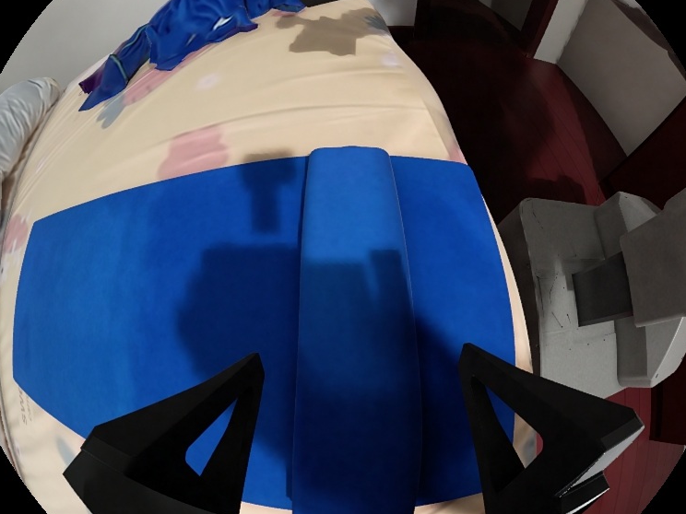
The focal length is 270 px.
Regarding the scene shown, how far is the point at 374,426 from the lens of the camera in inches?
5.06

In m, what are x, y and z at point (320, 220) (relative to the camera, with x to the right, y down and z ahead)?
(-0.015, -0.024, 0.175)

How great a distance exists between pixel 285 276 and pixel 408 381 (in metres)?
0.113

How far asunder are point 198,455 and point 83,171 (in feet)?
1.450

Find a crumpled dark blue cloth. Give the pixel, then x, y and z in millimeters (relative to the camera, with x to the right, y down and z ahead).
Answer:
[117, 73], at (-453, -372, 313)

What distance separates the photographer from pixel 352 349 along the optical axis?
144 mm

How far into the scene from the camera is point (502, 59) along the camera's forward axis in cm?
109.3

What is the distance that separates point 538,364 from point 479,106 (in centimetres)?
103.7

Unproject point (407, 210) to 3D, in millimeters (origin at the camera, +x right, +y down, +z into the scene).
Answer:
(51, -37, 208)

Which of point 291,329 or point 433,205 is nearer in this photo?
point 291,329

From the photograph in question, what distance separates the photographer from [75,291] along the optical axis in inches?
7.96

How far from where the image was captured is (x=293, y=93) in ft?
0.905

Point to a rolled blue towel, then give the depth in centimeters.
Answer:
(359, 462), 12.1 centimeters

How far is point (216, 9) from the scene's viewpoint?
0.953ft

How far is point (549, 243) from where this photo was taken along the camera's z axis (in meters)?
0.479

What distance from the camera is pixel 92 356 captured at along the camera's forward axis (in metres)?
0.178

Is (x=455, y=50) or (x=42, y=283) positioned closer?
(x=42, y=283)

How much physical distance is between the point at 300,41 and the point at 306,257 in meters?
0.365

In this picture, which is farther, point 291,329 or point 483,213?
point 483,213
